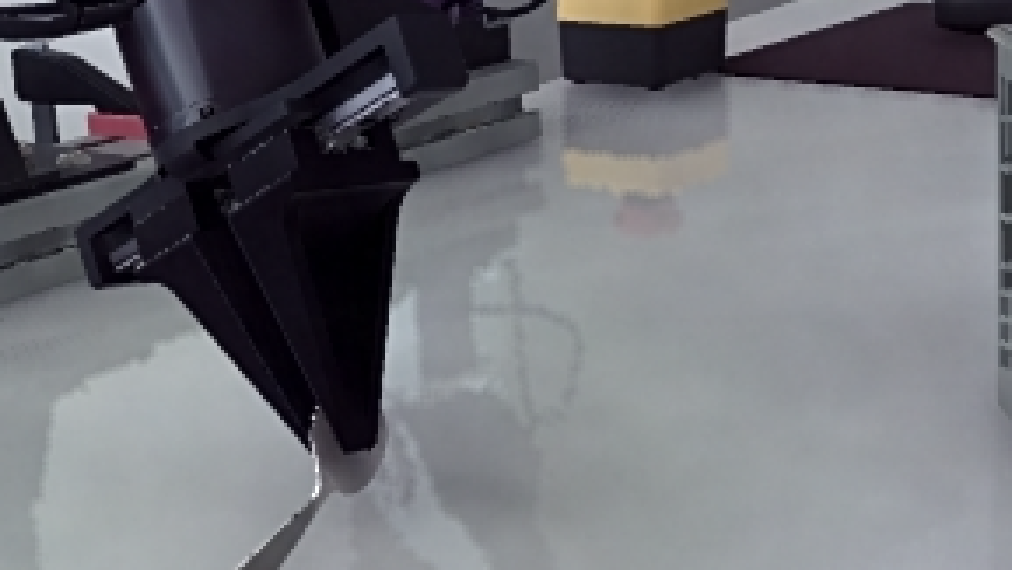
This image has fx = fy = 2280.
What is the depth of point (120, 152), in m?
1.003
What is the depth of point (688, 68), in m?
1.266
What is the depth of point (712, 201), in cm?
101.1
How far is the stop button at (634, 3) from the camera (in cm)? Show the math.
True span ≈ 9.6 cm
Edges: (556, 3), (728, 3)
Apparent span = 728 - 556 = 172 px
Depth = focal length · true span / apparent span = 2280 · 9.6 / 172 = 127.3 cm
